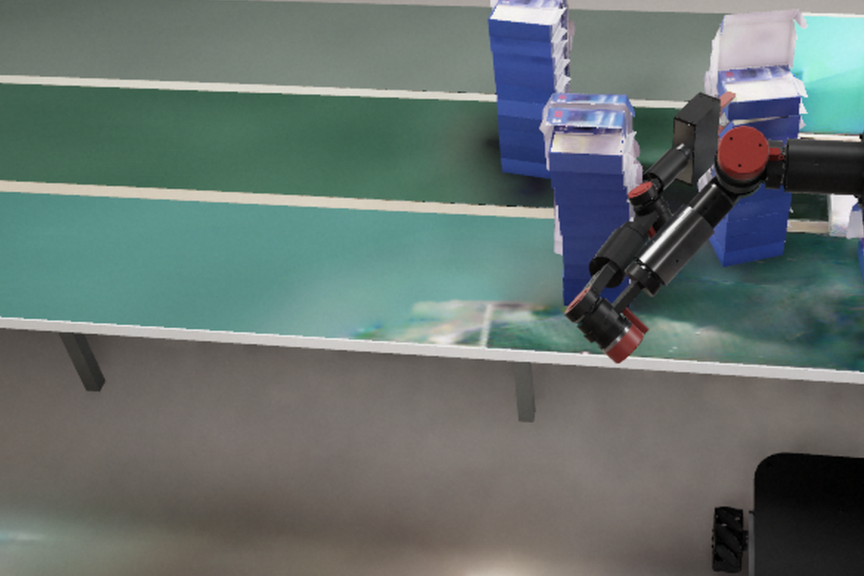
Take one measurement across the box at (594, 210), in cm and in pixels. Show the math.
Actual span ≈ 13.3 cm
Endpoints: (558, 212), (629, 209)
Apparent span = √((629 − 558)² + (212 − 209)²) = 71 px
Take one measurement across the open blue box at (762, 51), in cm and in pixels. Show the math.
Actual span ≈ 15.1 cm
Endpoints: (713, 56), (794, 49)
Apparent span = √((794 − 713)² + (56 − 49)²) = 81 px
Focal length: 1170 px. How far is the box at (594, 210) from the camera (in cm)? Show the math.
Depth = focal length × actual span / apparent span = 1170 × 13.3 / 71 = 219.2 cm
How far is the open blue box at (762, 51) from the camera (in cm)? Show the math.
Depth = focal length × actual span / apparent span = 1170 × 15.1 / 81 = 218.1 cm
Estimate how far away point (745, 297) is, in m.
2.40
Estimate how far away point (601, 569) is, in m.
2.78
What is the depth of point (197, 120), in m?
2.94
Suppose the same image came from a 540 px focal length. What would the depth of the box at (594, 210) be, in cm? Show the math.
Depth = focal length × actual span / apparent span = 540 × 13.3 / 71 = 101.2 cm
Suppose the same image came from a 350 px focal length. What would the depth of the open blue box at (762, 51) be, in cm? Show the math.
Depth = focal length × actual span / apparent span = 350 × 15.1 / 81 = 65.2 cm
